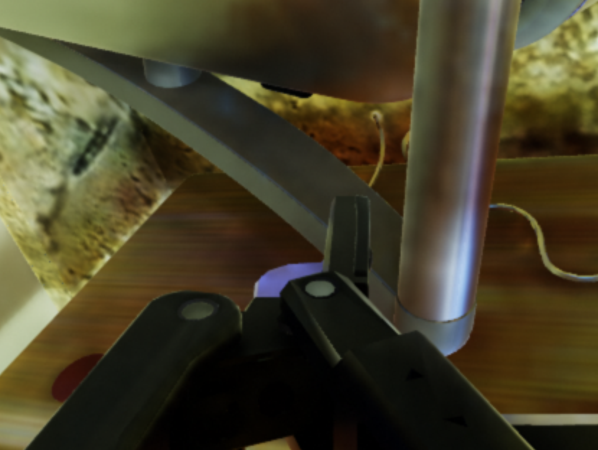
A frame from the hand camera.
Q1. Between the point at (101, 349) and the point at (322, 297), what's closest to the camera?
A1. The point at (322, 297)

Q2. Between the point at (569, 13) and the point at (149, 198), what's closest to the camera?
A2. The point at (569, 13)

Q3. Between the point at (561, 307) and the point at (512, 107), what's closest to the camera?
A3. The point at (561, 307)

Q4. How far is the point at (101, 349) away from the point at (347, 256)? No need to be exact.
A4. 25 cm

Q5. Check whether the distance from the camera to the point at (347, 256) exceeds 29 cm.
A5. No

